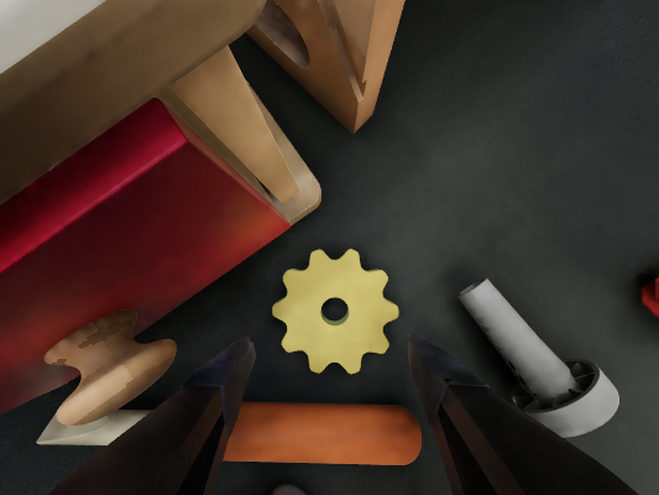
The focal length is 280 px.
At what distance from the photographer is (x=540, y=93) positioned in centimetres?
13.3

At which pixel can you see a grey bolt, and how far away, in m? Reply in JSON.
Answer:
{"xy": [563, 397], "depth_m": 0.104}

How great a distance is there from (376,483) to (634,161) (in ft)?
0.614

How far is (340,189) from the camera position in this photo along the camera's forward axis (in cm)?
13.1

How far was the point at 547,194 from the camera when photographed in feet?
0.431

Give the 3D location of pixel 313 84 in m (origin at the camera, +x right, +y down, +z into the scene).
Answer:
(-0.007, -0.069, 0.120)

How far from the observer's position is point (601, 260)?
130 millimetres

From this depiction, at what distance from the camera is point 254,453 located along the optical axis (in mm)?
107

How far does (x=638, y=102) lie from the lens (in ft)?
0.435

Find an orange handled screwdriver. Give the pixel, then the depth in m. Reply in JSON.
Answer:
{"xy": [397, 437], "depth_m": 0.108}

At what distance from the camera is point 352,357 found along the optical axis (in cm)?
11.9

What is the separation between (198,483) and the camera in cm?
7.9

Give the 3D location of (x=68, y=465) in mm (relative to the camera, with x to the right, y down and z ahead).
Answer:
(-119, 99, 127)

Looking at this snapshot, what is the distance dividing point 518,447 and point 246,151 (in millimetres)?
89

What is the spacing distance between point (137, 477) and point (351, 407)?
0.079 meters

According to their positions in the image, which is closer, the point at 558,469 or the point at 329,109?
the point at 558,469

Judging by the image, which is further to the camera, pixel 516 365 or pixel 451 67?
pixel 451 67

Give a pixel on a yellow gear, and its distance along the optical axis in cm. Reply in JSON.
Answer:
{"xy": [310, 292], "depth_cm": 12.0}

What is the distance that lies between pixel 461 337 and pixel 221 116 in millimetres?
129

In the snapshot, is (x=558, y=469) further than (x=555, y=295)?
No
